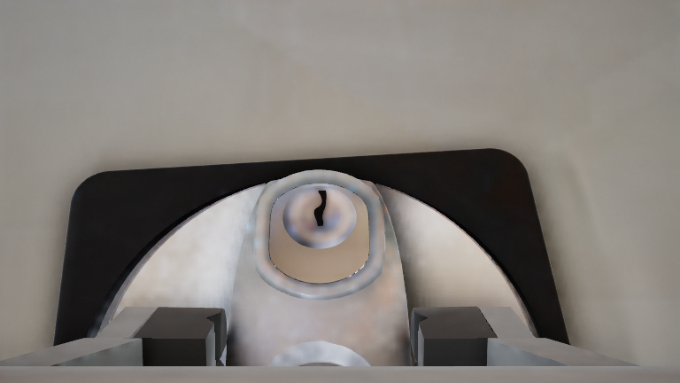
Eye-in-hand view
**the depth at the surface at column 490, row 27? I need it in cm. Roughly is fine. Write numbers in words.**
seventeen centimetres

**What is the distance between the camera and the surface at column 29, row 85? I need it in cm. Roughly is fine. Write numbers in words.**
sixteen centimetres

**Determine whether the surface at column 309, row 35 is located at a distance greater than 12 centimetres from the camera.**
yes

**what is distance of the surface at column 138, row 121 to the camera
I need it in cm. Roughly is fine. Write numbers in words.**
fifteen centimetres

